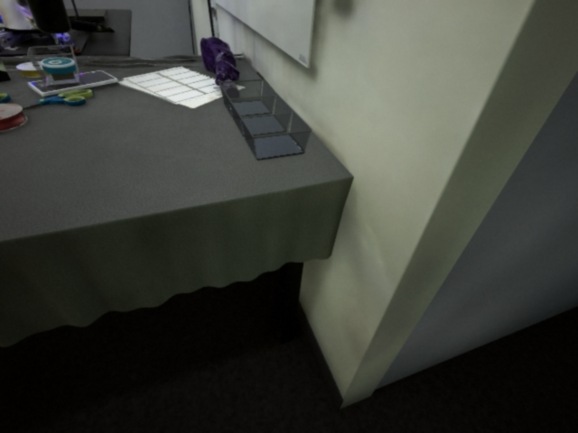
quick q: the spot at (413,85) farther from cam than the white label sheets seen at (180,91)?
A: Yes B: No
B
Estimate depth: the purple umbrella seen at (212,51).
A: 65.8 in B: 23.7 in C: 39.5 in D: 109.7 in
C
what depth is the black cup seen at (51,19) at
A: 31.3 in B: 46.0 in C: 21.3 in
A
